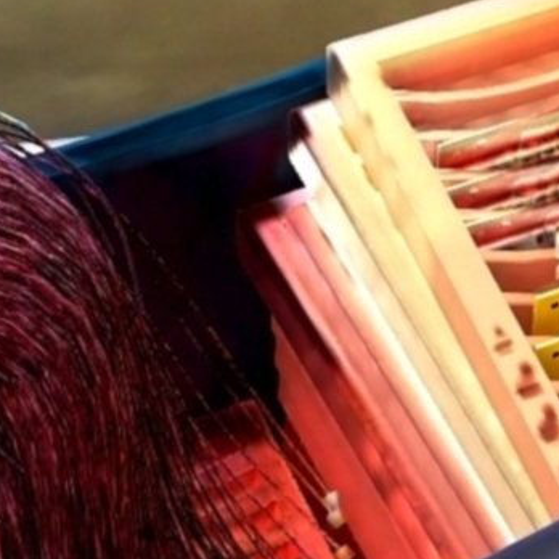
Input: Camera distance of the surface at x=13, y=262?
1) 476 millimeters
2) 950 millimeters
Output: 2)
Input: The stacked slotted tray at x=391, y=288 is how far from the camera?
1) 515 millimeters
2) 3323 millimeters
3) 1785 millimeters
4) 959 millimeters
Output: 4)
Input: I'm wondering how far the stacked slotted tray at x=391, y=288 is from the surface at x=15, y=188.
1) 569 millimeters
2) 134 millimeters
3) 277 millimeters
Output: 2)
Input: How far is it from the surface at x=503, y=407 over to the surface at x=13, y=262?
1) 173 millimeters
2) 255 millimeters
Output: 1)
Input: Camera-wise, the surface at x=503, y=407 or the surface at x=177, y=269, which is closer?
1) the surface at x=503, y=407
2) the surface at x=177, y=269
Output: 1)
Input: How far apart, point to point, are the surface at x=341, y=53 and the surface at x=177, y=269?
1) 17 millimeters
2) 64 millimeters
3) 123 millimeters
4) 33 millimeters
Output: 3)
